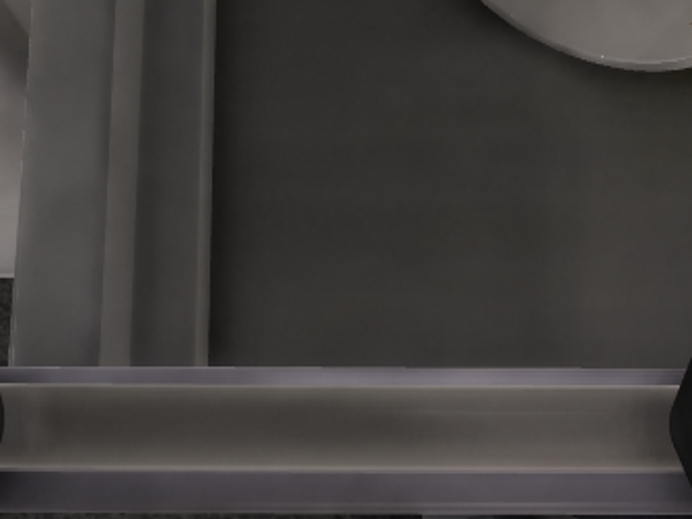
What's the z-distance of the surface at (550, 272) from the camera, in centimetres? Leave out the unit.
24.7
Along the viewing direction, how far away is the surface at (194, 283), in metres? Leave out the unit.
0.219
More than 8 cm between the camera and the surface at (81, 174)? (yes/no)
yes
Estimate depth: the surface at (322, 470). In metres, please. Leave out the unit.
0.109
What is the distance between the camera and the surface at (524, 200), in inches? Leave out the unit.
9.8
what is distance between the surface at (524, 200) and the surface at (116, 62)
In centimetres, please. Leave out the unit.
12.4
